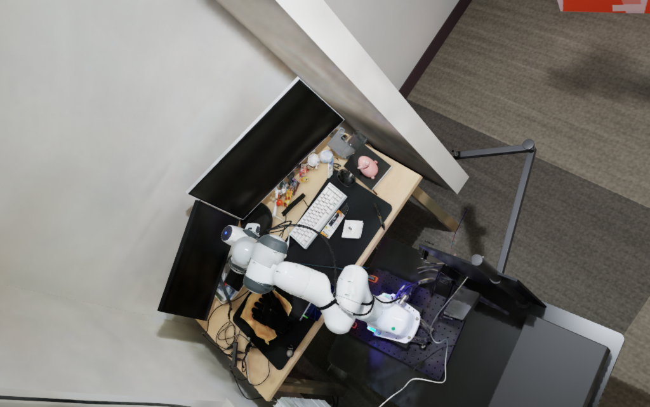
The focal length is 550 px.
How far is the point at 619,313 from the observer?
8.258 feet

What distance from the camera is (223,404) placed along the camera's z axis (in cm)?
254.3

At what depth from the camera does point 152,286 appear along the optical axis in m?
2.832

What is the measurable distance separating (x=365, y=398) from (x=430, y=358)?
3.261ft

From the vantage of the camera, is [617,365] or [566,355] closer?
[566,355]

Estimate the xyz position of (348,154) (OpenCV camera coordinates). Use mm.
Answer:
(115, -237, 2637)

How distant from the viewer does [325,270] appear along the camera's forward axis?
8.253 ft

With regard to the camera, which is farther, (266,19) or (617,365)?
(617,365)

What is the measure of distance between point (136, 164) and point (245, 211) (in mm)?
562

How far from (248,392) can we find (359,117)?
4.963ft

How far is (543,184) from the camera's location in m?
2.894

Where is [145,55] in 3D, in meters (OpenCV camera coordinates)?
(-0.733, -0.604, 2.239)

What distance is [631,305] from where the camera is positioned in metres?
2.502

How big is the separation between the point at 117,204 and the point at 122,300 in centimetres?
56.0

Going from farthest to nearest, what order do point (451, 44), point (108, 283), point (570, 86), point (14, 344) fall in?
point (451, 44) > point (570, 86) > point (108, 283) > point (14, 344)

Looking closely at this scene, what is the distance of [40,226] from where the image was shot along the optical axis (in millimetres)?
2273

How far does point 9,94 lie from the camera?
196.4 cm
